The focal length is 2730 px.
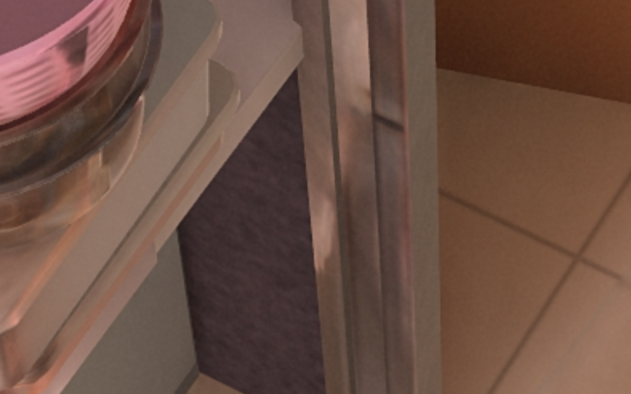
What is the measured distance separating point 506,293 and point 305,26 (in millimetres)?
809

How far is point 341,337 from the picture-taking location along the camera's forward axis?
2475 mm

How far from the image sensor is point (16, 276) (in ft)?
5.834

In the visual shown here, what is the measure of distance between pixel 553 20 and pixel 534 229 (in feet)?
0.734

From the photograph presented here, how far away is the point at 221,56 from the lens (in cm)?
210.1

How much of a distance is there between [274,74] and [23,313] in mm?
399

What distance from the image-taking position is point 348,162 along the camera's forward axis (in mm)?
2243

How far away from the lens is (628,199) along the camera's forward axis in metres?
2.913

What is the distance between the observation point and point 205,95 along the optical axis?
1951mm

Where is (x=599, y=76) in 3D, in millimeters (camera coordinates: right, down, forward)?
(308, -131, 2954)

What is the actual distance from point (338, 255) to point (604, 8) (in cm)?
62.5

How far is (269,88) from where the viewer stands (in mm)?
2110

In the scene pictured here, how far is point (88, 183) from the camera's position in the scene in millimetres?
1772

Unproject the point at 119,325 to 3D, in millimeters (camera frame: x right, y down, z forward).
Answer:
(-180, 118, 2510)

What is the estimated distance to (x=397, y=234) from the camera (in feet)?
7.422

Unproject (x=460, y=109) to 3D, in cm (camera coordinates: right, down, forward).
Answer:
(15.9, -9.6, 298.5)
